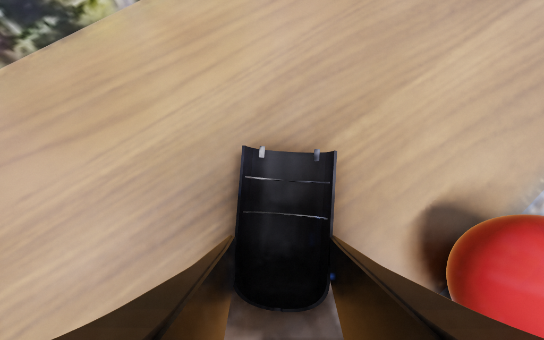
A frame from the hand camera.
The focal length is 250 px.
The battery cover at 297,188 sits 11.9cm from the camera.
The photo places point 431,33 at a depth of 17.6cm.
By my estimate, point 108,106 is 15.8cm from the camera.
